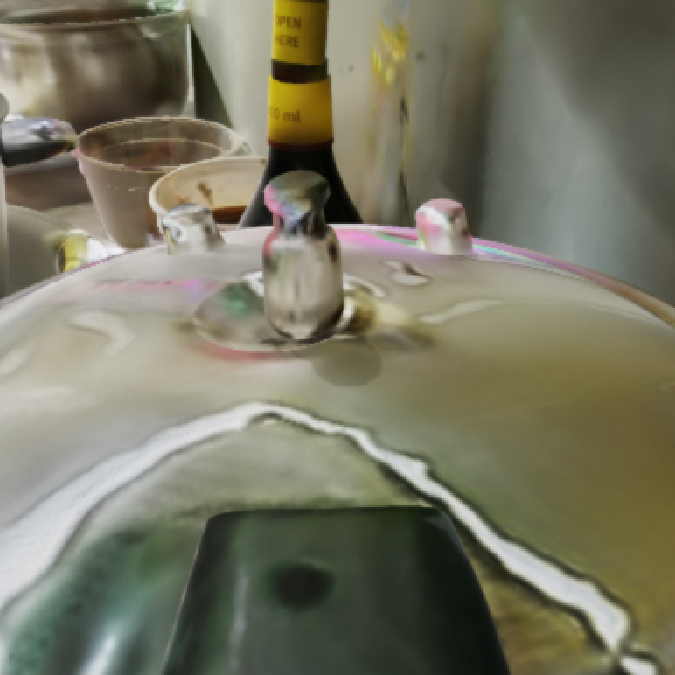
1. Could you tell me how far apart pixel <598, 649> and pixel <541, 371> really are?
7.7 centimetres
2. How far does pixel <119, 642> lie from the point of view of this shot?
About 15.3 centimetres.
3. How far is pixel <527, 523> from me, looking through this camera?
It's roughly 17.2 centimetres from the lens.
4. Pixel <81, 14> closer than 60 centimetres to the lens? Yes or no?
no
5. Could you estimate how far pixel <226, 528> is from the camera?
Maybe 15.3 centimetres.
6. Could you estimate how far pixel <598, 649> is from the camera?
Depth: 15.5 centimetres.
7. Of the two, pixel <224, 530> and pixel <541, 371>, which is closest to the camera?
Pixel <224, 530> is nearer the lens.
8. Roughly how far is pixel <527, 523> from pixel <224, 530> in the actual scene?
Best guess: 6.3 centimetres.
